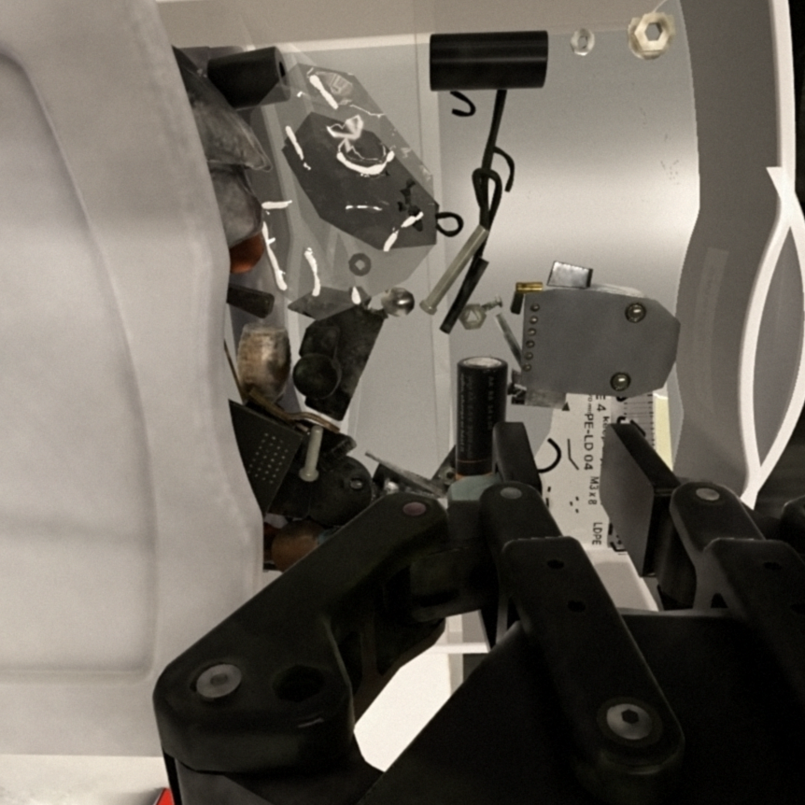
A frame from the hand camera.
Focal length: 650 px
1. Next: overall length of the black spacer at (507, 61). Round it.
0.03 meters
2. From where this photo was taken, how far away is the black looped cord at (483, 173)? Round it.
0.16 meters
